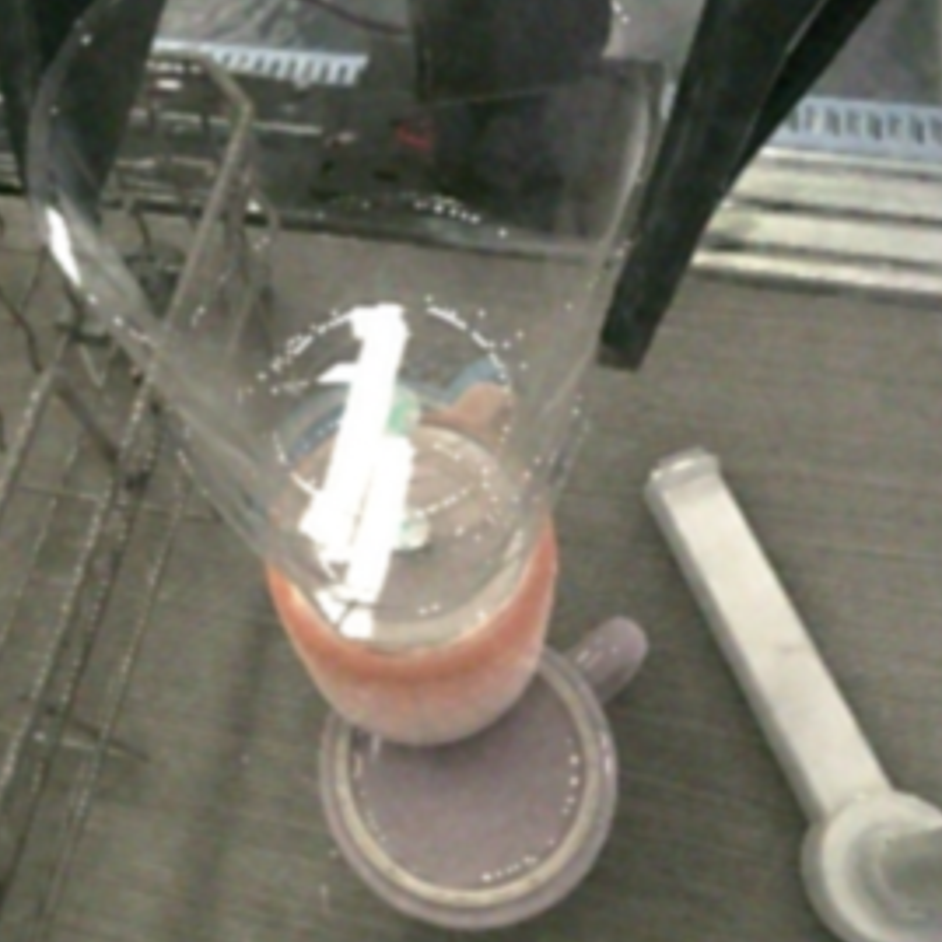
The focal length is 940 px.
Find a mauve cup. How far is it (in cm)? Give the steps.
Position in the image: (513, 793)
Endpoints: (336, 843), (615, 754)
Span in pixels = sqrt((615 - 336)^2 + (843 - 754)^2) = 293 px
Actual span ≈ 10.0 cm
Depth = focal length * actual span / span in pixels = 940 * 10.0 / 293 = 32.1 cm
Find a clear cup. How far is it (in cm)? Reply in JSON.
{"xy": [428, 173], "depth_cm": 17.4}
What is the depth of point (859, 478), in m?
0.443
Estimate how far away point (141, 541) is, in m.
0.463
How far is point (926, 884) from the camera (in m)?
0.293
